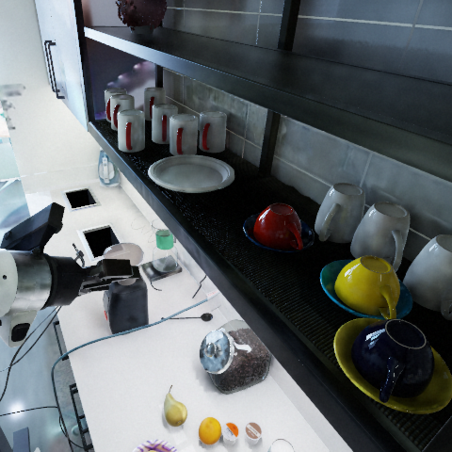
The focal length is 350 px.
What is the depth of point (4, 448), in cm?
122.9
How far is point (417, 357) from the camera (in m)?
0.398
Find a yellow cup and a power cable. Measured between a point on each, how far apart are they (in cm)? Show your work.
Yellow cup: at (354, 282), depth ~ 52.0 cm
Power cable: at (211, 299), depth ~ 121.4 cm
Gap in the image plane ~ 24.9 cm
Depth gap = 121.4 - 52.0 = 69.4 cm
Total distance = sqrt(gap in the image plane**2 + depth gap**2) = sqrt(24.9**2 + 69.4**2) = 73.7 cm
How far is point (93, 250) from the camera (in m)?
1.962
